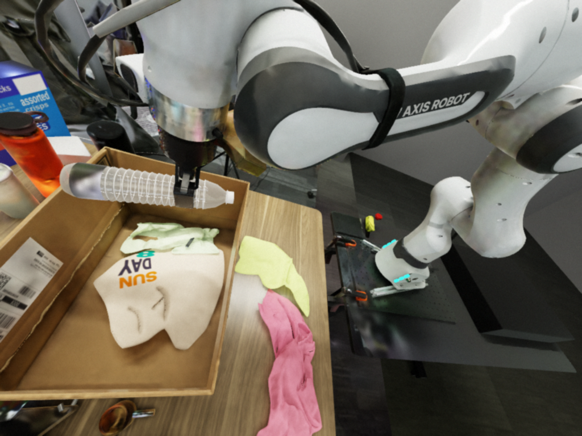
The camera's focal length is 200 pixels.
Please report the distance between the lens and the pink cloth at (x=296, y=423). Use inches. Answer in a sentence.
It's roughly 18.9 inches from the lens.
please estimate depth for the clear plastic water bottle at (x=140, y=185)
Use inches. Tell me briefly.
Approximately 13.5 inches.
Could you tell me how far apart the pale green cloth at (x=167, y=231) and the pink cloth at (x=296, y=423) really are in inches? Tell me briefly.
roughly 25.2 inches
